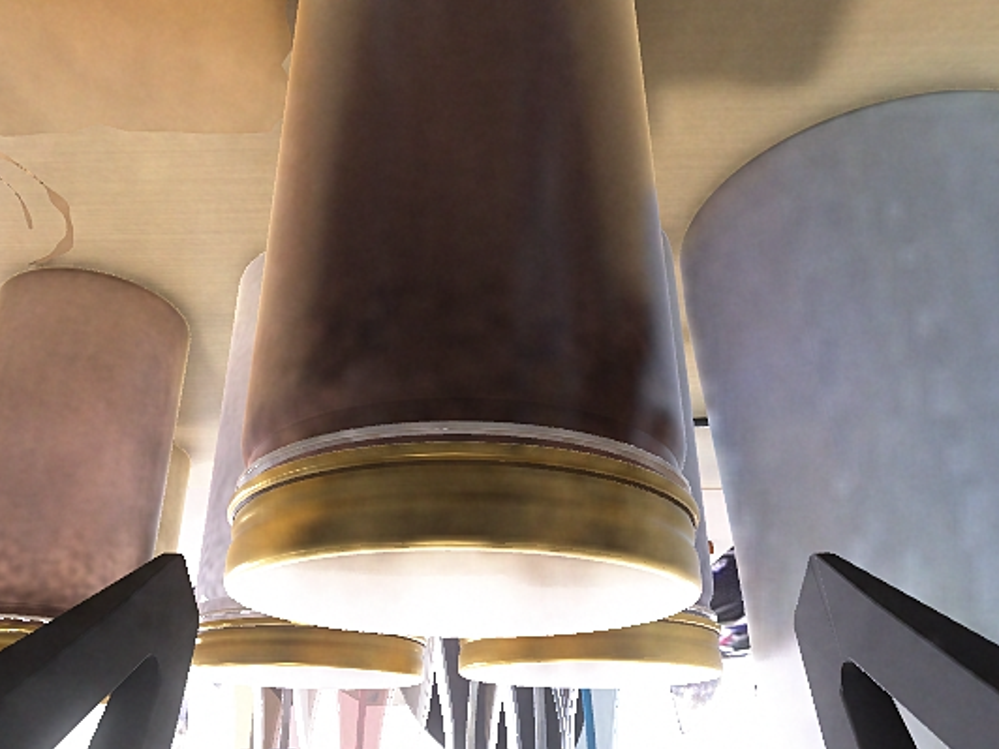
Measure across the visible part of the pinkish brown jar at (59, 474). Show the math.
Actual span ≈ 15.2 cm
Edge pixels: (16, 624), (117, 276)
Apparent span = √((117 − 16)² + (624 − 276)²) = 362 px
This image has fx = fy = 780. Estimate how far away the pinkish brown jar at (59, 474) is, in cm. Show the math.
Distance = focal length × actual span / apparent span = 780 × 15.2 / 362 = 32.8 cm
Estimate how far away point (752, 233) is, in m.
0.27
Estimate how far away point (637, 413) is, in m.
0.13
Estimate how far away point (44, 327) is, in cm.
33.2
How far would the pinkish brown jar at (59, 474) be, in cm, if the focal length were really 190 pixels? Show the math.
Distance = focal length × actual span / apparent span = 190 × 15.2 / 362 = 8.0 cm
